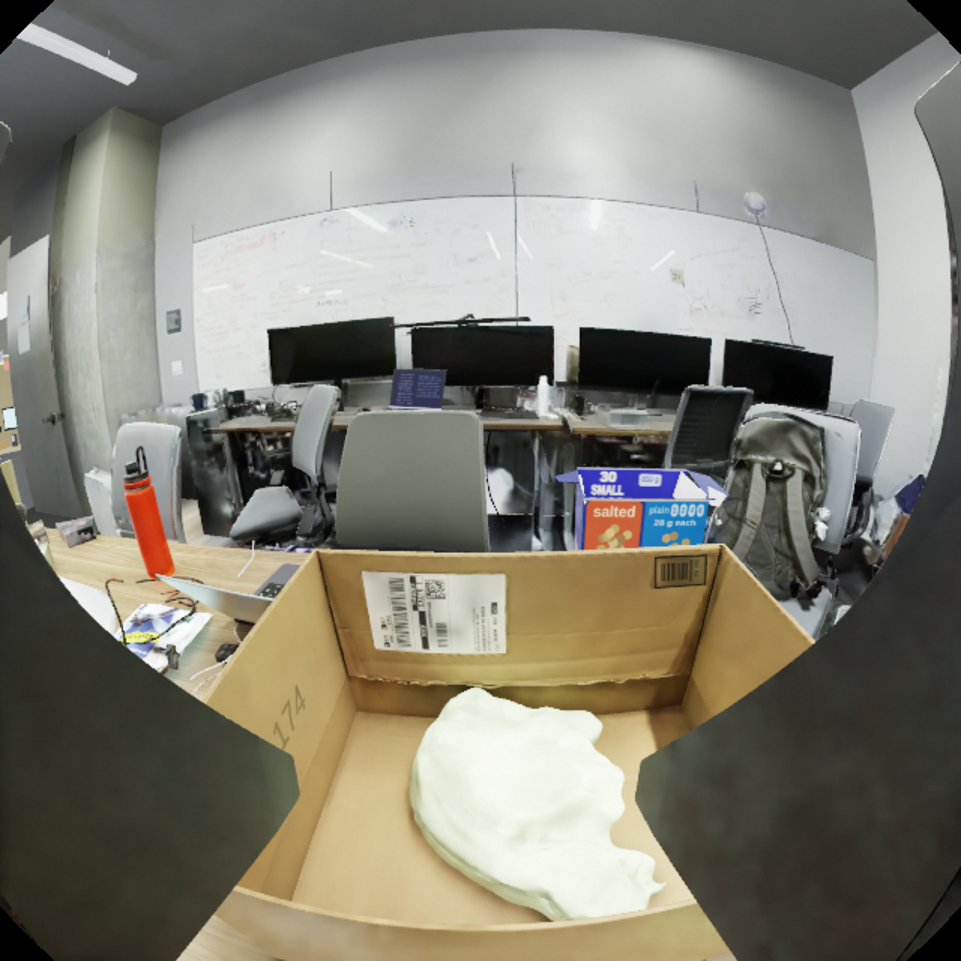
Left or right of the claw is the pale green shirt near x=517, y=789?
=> right
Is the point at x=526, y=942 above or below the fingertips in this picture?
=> Below
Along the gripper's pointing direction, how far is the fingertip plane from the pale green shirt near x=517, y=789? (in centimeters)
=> 29.0
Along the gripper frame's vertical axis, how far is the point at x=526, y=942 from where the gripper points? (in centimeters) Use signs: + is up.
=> -14.9
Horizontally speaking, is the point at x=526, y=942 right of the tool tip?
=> Yes
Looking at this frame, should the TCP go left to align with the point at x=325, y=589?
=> Yes
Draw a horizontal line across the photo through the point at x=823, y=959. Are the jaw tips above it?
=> Yes
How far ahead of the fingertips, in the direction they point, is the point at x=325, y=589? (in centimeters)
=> 39.4
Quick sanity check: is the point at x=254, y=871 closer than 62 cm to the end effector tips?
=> Yes
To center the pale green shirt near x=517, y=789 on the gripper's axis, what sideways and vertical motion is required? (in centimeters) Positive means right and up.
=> [3.8, -21.3]
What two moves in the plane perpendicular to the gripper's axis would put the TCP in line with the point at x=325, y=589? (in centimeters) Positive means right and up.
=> [-17.2, -3.3]
